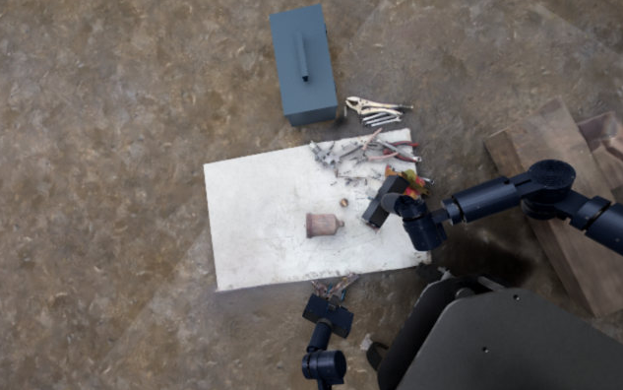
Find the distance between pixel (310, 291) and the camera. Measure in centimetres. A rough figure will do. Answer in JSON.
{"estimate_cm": 104}
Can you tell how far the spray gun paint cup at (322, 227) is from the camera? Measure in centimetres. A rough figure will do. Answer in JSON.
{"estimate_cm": 95}
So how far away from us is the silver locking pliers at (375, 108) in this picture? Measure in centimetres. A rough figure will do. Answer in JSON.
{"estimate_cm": 103}
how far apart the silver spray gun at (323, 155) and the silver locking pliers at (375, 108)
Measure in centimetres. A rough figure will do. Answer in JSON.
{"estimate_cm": 27}
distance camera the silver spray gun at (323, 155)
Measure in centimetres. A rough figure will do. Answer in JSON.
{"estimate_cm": 102}
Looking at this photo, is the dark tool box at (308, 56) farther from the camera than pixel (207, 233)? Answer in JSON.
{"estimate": false}
